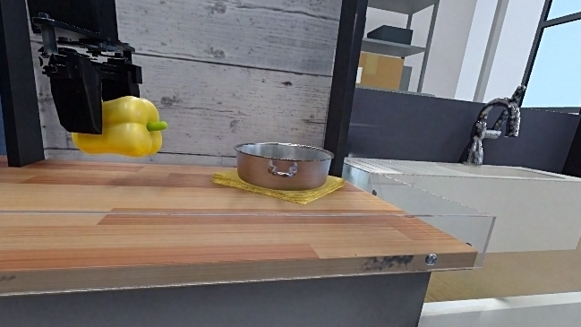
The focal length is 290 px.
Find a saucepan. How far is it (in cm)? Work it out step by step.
Position in the image: (297, 161)
Endpoints: (237, 163), (329, 170)
Span in pixels = sqrt((329 - 237)^2 + (170 - 163)^2) = 92 px
Physical span ≈ 8.5 cm
Distance = focal length * physical span / span in pixels = 290 * 8.5 / 92 = 26.8 cm
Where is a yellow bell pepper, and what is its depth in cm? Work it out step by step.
Position in the image: (131, 125)
Endpoints: (117, 153), (122, 96)
Span in pixels = sqrt((122 - 117)^2 + (153 - 96)^2) = 57 px
Physical span ≈ 4.1 cm
Distance = focal length * physical span / span in pixels = 290 * 4.1 / 57 = 20.9 cm
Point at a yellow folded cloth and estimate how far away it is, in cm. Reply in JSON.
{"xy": [230, 180], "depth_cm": 28.4}
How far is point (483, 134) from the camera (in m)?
0.438
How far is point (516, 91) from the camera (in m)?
0.419
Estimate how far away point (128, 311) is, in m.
0.158
